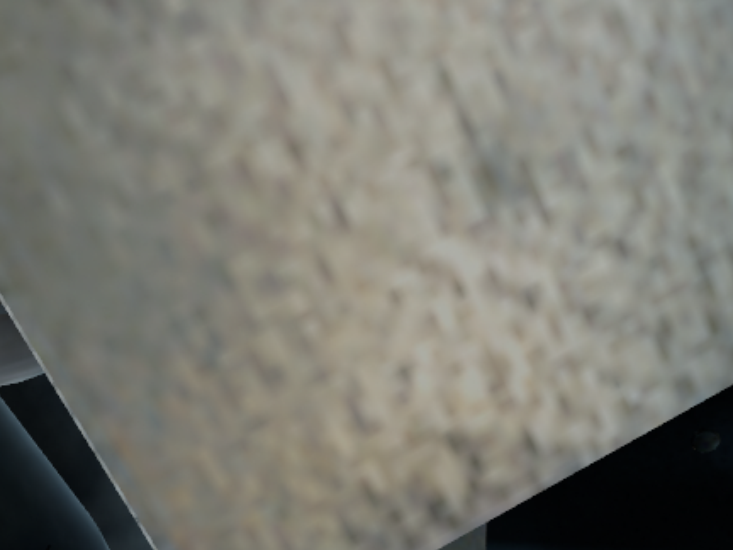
Can you estimate how far pixel (682, 489) is from pixel (621, 70) in millimeters?
45 mm.

From this vantage point, how far off is pixel (307, 486) in millimeters?
72 mm.

what is distance of pixel (698, 0) to the camera
Measure in millimeters.
70 mm.

Guess how far pixel (128, 443) is from the lens. Measure in millimeters.
69 mm.

Please compute the straight-line distance between pixel (153, 282) and pixel (128, 443). Measure in millimeters.
11 mm.

Which one's further back, pixel (621, 70) or pixel (682, 489)?
Pixel (682, 489).

Could you tell me how far apart pixel (307, 486) and pixel (104, 345) really are in millimeters?
17 mm.

